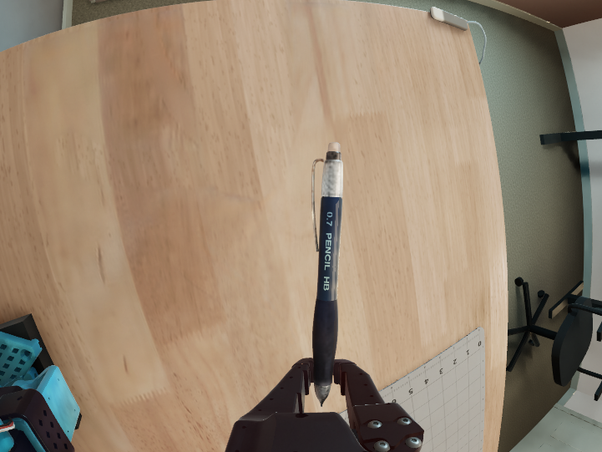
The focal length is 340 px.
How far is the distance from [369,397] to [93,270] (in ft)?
0.713

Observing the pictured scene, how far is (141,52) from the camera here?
0.755 feet

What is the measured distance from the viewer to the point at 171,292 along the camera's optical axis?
0.254 meters

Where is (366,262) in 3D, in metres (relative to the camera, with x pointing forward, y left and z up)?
(0.321, -0.063, -0.035)

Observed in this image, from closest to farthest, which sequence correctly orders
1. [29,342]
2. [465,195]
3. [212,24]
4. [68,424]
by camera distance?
[68,424] → [29,342] → [212,24] → [465,195]

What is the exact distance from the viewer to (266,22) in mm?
266

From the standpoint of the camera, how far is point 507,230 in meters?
1.733

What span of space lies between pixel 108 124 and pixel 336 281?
206mm

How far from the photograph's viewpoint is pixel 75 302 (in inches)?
8.80

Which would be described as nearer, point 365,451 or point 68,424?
point 365,451

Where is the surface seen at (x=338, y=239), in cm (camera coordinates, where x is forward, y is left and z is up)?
(16.0, -1.8, -0.6)

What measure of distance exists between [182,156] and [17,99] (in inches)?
6.04

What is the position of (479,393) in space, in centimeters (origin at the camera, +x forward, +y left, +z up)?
(41.4, -26.3, -24.8)

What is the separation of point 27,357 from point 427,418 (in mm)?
443

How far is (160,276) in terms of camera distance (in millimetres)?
250

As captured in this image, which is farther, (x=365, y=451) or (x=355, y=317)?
(x=355, y=317)

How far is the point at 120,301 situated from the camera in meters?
0.238

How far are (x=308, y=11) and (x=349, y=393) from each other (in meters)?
0.312

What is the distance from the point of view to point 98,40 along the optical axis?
0.704 feet

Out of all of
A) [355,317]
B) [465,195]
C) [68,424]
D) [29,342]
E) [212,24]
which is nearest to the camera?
[68,424]

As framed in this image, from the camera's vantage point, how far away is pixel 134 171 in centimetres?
23.8

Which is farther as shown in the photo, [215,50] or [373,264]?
[373,264]

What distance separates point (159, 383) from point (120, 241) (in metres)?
0.122
